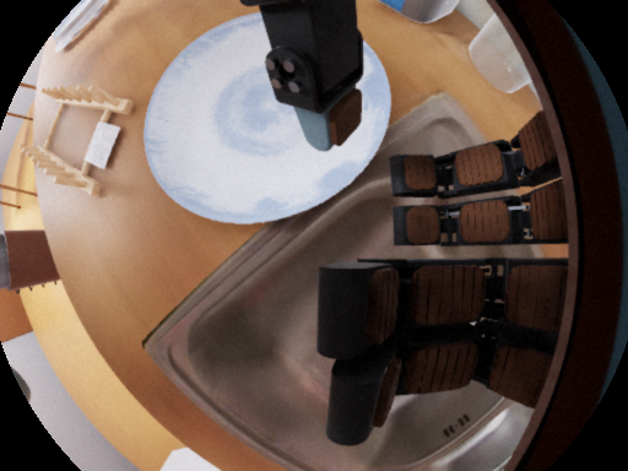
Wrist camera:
Please determine how far apart the light wooden dish rack at (106, 144) and point (58, 196) are. -> Around 6.0 inches
Tell me by how much point (58, 196) is farther from the camera than point (368, 108). -> Around 1.0 inches
Work out how far point (112, 179) is from the camera's viewpoint. -> Around 7.1 inches
Find the depth of the light wooden dish rack at (106, 144). -> Around 6.7 inches
Please report the distance between the lens and point (244, 337). -> Around 12.4 inches
Depth to point (156, 104), please. -> Around 5.8 inches
Tell me the distance from the viewpoint to point (80, 265). -> Around 7.2 inches
Using depth, how far is point (112, 179) from point (101, 107)? -> Around 4.3 inches
